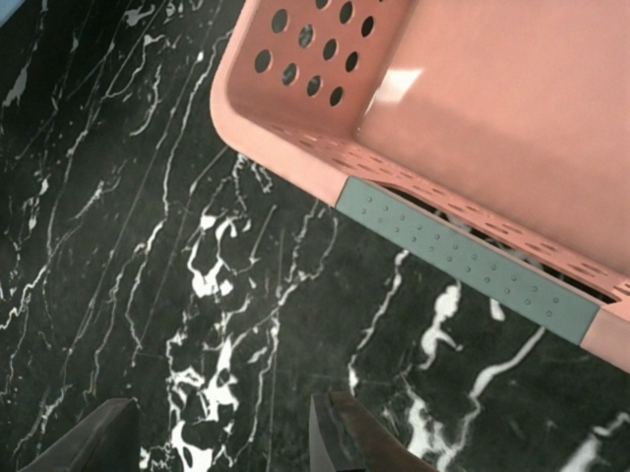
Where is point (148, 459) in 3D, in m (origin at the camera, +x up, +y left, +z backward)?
(-0.110, 0.082, -0.365)

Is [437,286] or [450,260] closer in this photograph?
[450,260]

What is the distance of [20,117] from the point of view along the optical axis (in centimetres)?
44.2

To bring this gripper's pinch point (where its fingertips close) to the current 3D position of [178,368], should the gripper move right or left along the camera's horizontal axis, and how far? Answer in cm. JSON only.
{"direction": "left", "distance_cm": 5.1}

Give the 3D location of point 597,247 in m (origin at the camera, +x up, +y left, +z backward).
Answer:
(-0.004, -0.098, -0.258)

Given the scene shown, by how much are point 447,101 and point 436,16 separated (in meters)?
0.036

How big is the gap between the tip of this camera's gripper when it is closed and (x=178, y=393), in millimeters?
230

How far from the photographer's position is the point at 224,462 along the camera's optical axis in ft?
1.113

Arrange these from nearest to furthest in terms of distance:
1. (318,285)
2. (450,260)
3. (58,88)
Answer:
(450,260) < (318,285) < (58,88)

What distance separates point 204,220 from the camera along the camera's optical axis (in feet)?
1.175

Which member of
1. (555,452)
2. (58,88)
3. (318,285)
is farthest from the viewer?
(58,88)

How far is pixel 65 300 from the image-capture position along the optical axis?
407 mm

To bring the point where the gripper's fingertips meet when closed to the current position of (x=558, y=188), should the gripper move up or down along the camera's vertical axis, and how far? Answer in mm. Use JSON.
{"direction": "up", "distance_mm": 45}

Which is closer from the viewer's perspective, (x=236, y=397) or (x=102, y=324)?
(x=236, y=397)

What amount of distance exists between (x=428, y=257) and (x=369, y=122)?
12.0 centimetres

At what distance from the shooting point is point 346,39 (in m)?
0.284

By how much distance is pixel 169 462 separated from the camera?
35.7 centimetres

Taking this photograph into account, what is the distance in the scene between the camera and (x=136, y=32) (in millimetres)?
395

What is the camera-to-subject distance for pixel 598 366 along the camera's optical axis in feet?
0.841

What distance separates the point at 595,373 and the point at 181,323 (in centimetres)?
19.2

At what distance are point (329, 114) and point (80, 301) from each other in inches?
7.40

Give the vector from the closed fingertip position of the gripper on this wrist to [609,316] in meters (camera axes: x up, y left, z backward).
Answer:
(0.008, -0.086, -0.039)

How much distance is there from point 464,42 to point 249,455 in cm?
19.9

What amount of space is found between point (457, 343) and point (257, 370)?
3.79 inches

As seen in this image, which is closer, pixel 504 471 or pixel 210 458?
pixel 504 471

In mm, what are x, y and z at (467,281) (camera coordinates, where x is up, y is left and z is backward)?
(-12, -41, -198)

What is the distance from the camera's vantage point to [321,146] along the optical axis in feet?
0.842
